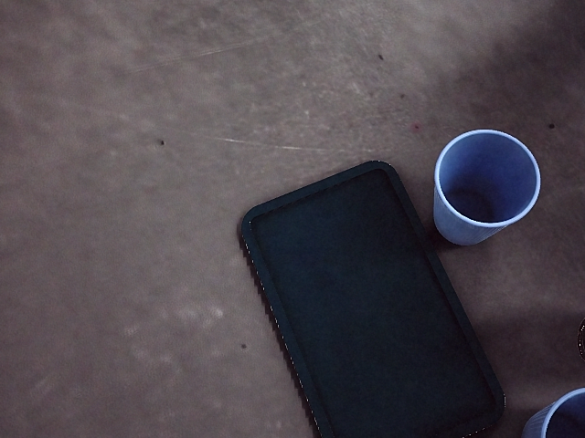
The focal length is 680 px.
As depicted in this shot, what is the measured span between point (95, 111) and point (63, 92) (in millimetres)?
43

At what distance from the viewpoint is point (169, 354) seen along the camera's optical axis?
24.74 inches

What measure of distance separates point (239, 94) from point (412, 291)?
0.268 m

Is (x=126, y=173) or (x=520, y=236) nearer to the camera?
(x=520, y=236)

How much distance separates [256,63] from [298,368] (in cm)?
31.7

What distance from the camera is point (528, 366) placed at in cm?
60.5

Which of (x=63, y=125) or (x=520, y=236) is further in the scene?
(x=63, y=125)

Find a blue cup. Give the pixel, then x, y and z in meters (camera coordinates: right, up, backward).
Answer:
(476, 166), at (0.165, 0.047, -0.610)

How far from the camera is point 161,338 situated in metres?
0.633

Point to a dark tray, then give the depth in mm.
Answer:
(314,245), 645 mm

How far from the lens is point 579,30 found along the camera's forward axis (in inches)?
27.53

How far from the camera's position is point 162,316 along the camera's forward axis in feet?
2.098

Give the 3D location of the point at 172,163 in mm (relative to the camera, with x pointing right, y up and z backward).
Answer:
(-121, 56, -685)

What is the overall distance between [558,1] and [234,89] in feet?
1.149

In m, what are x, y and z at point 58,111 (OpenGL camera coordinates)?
(-0.245, 0.112, -0.710)

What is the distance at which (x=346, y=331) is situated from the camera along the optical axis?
2.032 ft

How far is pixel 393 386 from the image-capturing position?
0.602 metres

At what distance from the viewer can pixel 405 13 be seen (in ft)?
2.357

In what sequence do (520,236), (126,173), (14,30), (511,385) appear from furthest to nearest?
(14,30), (126,173), (520,236), (511,385)
